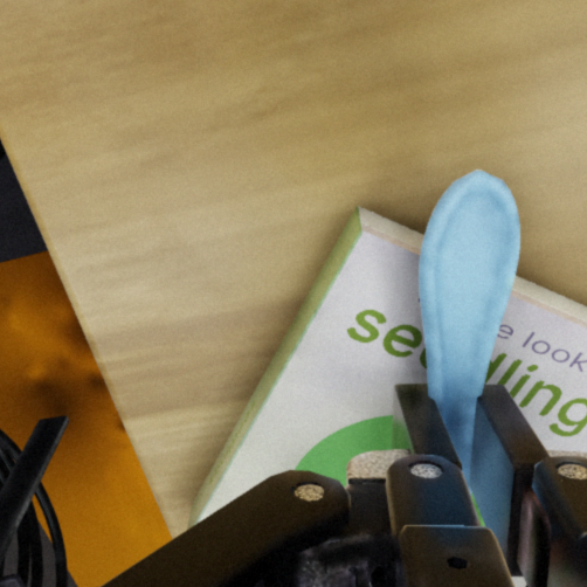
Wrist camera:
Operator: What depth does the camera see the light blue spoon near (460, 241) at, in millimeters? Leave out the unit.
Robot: 146
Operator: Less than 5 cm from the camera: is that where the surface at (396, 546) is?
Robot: nope
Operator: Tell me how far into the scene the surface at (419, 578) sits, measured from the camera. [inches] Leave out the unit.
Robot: 3.5
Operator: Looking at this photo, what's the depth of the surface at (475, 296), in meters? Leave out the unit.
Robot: 0.152
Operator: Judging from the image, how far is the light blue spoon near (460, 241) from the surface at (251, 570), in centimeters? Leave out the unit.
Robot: 7.3
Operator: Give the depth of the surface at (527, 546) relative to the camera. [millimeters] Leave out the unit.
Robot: 129
